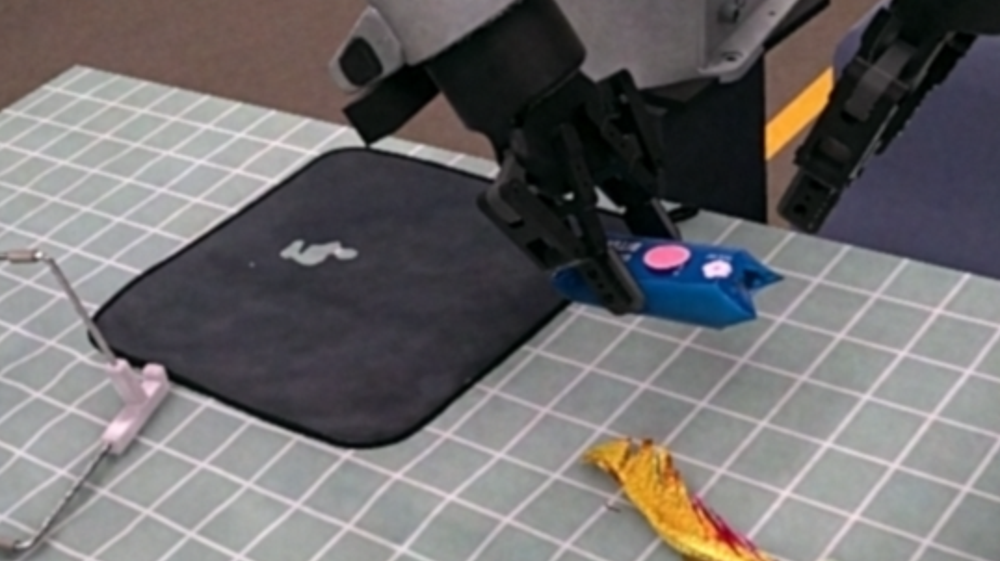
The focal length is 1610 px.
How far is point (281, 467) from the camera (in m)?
0.95
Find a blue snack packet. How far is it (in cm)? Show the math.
Pixel: (714, 277)
Edges: (686, 324), (696, 243)
Apparent size = sqrt((696 - 686)**2 + (324 - 243)**2) = 82 px
True size ~ 4.5 cm
Distance from the camera = focal length * true size / apparent size = 1610 * 4.5 / 82 = 88.4 cm
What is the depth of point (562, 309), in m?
1.03
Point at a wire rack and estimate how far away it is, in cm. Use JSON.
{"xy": [151, 392], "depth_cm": 101.6}
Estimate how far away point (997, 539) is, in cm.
80.3
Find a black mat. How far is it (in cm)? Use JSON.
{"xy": [333, 318], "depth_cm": 106.7}
